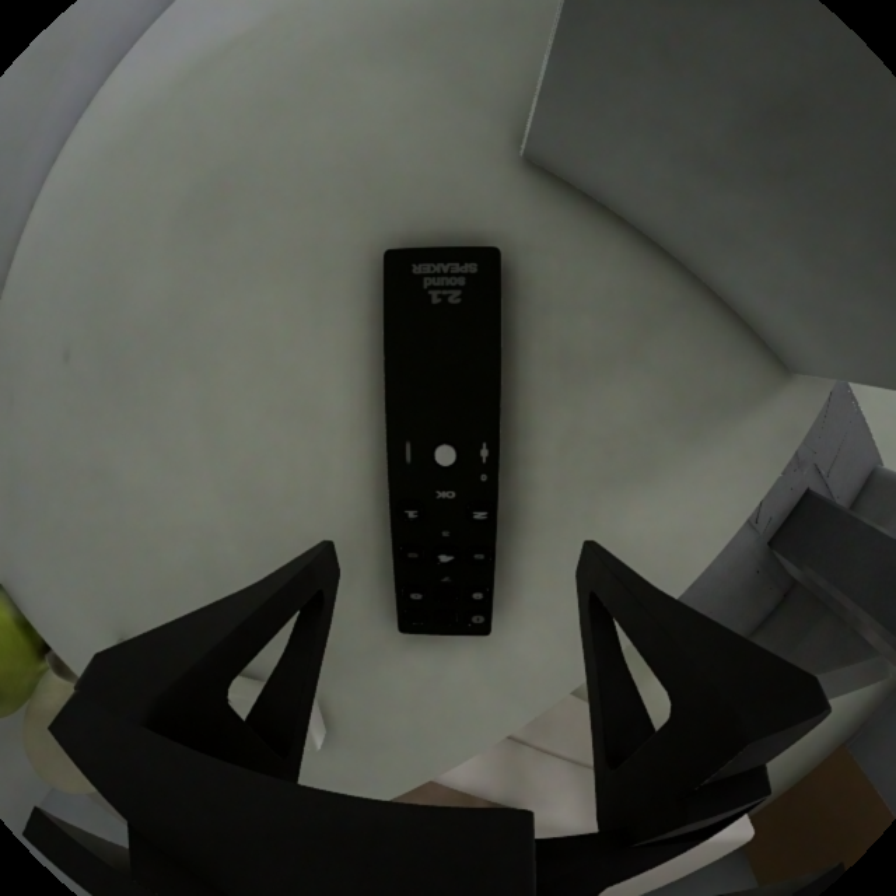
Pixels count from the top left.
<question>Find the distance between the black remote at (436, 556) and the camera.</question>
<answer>Roughly 14.7 centimetres.</answer>
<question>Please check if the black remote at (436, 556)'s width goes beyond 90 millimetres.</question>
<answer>No.</answer>
